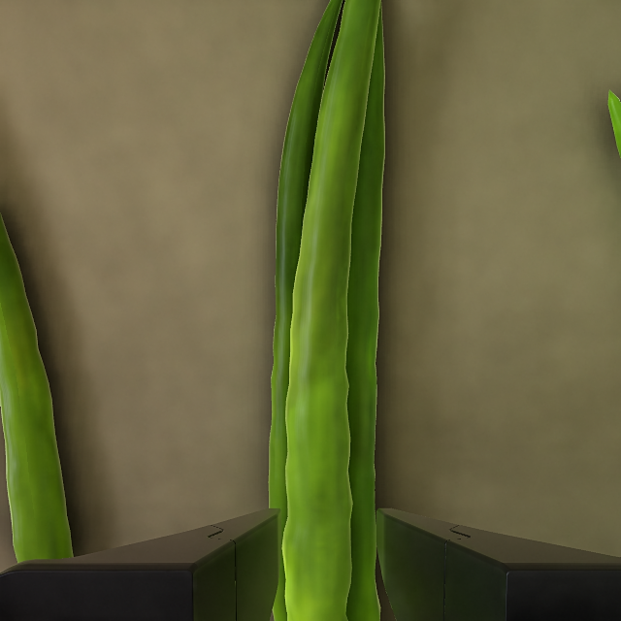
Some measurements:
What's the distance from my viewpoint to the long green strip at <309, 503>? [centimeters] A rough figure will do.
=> 14 cm
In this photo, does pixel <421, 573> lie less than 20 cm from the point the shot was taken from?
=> yes
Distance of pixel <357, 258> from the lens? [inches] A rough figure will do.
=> 6 in
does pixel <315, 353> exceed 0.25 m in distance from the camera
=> no
